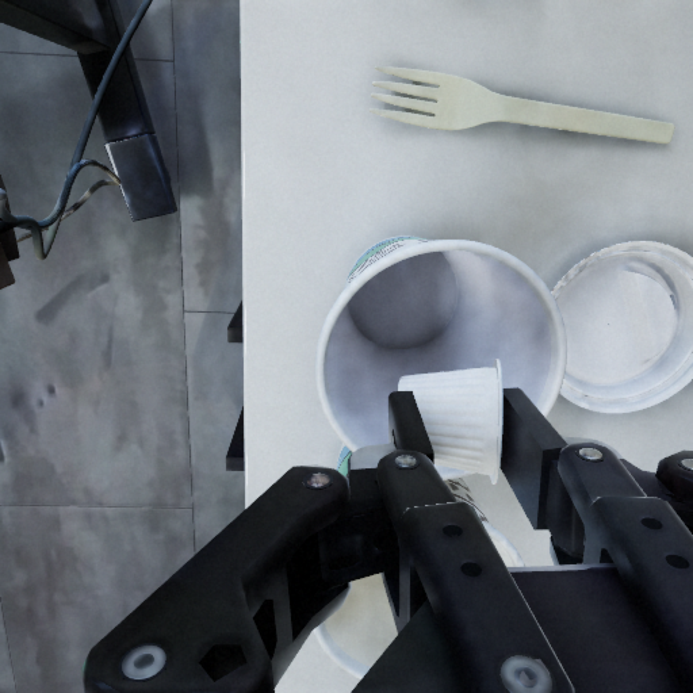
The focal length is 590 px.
**I'd like the distance from the camera to the small creamer tub at x=475, y=404.**
6 in.

**I'd like the distance from the camera to pixel x=10, y=104.**
42 in.

**I'd like the distance from the camera to the beige fork at x=468, y=99.**
11 in.

**I'd like the distance from the camera to pixel x=427, y=233.**
12 in.

**I'd like the distance from the camera to pixel x=650, y=492.**
5 in.

**I'd like the distance from the camera to pixel x=222, y=366.**
49 in.

